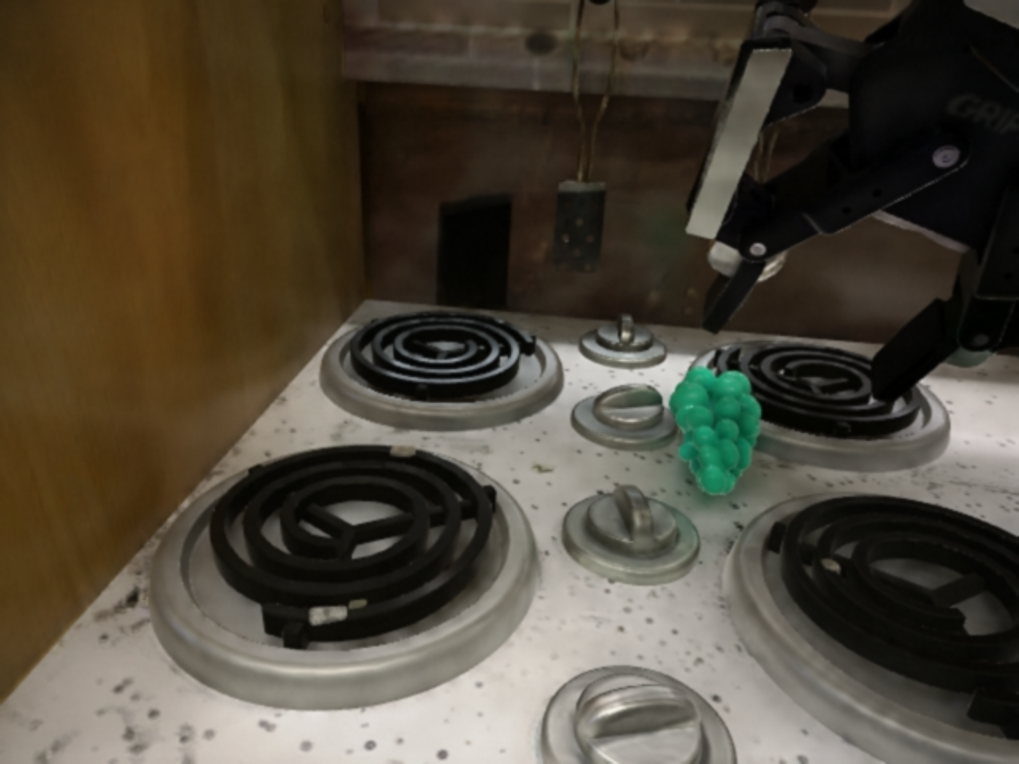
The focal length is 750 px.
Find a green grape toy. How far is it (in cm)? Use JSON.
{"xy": [728, 400], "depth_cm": 32.3}
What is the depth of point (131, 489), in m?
0.266
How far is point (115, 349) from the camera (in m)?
0.249
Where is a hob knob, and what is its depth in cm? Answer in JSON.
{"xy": [618, 524], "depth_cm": 28.5}
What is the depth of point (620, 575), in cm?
27.1
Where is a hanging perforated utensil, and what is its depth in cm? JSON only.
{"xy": [564, 222], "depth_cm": 42.4}
